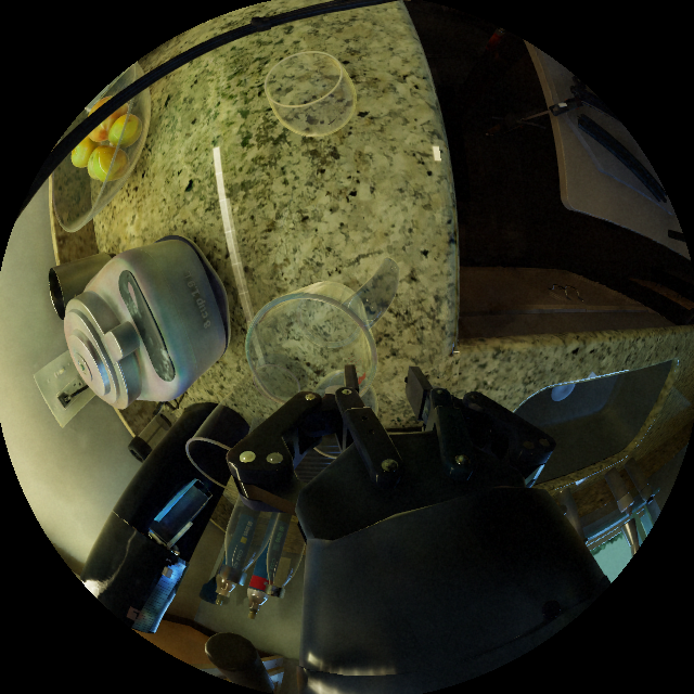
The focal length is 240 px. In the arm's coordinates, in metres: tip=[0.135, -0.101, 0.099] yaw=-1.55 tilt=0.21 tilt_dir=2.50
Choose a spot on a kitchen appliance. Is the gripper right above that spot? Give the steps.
Kitchen appliance: pixel (182, 306)
Where the gripper would land: (380, 311)
Error right in the image: about -0.211 m
Error up in the image: about 0.026 m
Image right, in the arm's axes = (cos(yaw), sin(yaw)) = (cos(-1.55), sin(-1.55)) = (0.021, -1.000)
Image up, in the arm's axes = (-sin(yaw), cos(yaw)) = (1.000, 0.021)
Move = error right * image right + error up * image up = -0.211 * (0.021, -1.000) + 0.026 * (1.000, 0.021) = (0.022, 0.212) m
Target = tip + move = (0.135, -0.101) + (0.022, 0.212) = (0.157, 0.111) m
Length of the move = sqrt(0.022^2 + 0.212^2) = 0.213 m
Lined up (within 0.02 m)? 0.213 >= 0.02, so no
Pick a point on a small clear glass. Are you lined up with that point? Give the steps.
Small clear glass: pixel (305, 101)
Where the gripper would land: (380, 311)
Error right in the image: about -0.099 m
Error up in the image: about 0.262 m
Image right, in the arm's axes = (cos(yaw), sin(yaw)) = (cos(-1.55), sin(-1.55)) = (0.021, -1.000)
Image up, in the arm's axes = (-sin(yaw), cos(yaw)) = (1.000, 0.021)
Move = error right * image right + error up * image up = -0.099 * (0.021, -1.000) + 0.262 * (1.000, 0.021) = (0.260, 0.105) m
Target = tip + move = (0.135, -0.101) + (0.260, 0.105) = (0.395, 0.004) m
Length of the move = sqrt(0.260^2 + 0.105^2) = 0.280 m
Lined up (within 0.02 m)? 0.280 >= 0.02, so no
